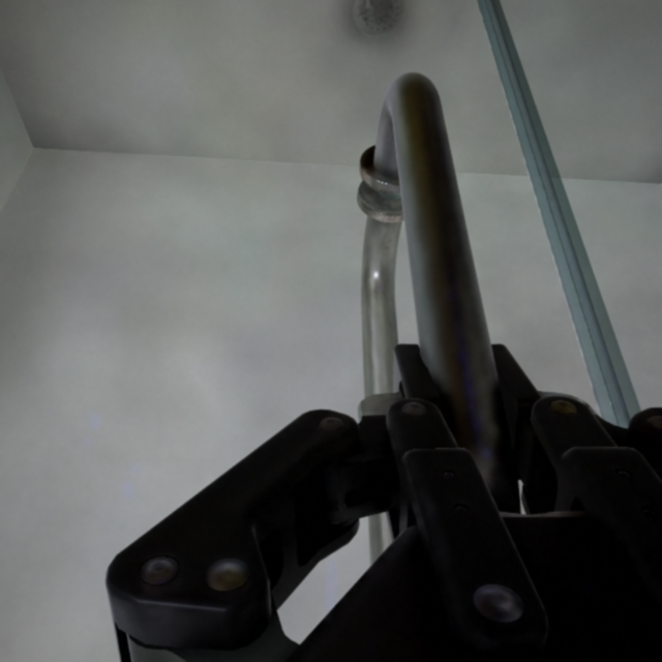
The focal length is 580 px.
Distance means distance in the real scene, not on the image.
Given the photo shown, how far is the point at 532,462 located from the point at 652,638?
0.190ft

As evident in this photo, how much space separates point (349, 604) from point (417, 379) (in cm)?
7.2

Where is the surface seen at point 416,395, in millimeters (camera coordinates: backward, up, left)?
(-137, -15, -20)

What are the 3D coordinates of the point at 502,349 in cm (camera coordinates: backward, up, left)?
(-16.2, -0.5, -4.8)

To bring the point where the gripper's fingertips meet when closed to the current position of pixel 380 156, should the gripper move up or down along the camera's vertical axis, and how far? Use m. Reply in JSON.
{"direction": "up", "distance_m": 0.094}

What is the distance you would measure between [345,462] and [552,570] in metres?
0.045

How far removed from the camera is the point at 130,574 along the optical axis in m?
0.082

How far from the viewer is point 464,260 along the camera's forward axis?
167 millimetres

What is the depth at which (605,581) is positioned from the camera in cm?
8.3

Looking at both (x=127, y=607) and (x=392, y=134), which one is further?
(x=392, y=134)

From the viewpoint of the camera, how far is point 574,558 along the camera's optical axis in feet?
0.287

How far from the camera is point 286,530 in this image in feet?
0.346

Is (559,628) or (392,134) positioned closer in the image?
(559,628)

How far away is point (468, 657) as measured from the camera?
0.228ft

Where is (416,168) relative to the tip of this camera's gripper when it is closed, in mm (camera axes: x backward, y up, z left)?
(-19, 67, 6)

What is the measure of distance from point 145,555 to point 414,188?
0.139 m

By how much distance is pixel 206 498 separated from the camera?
0.098 meters

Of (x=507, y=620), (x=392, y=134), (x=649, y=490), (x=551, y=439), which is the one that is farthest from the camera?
(x=392, y=134)

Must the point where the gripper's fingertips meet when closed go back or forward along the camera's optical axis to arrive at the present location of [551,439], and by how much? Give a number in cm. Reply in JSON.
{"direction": "back", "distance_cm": 5.7}

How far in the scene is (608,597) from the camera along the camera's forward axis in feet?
0.263

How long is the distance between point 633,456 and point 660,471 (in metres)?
0.024

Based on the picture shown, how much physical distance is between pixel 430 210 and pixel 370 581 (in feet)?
0.397

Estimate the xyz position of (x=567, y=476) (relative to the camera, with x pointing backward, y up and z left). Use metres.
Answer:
(-0.104, -0.026, -0.042)

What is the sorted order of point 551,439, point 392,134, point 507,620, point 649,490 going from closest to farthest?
1. point 507,620
2. point 649,490
3. point 551,439
4. point 392,134

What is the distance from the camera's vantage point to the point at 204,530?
0.090 meters

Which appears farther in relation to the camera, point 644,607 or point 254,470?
point 254,470

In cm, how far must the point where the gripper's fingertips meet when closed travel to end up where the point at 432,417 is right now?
5.1
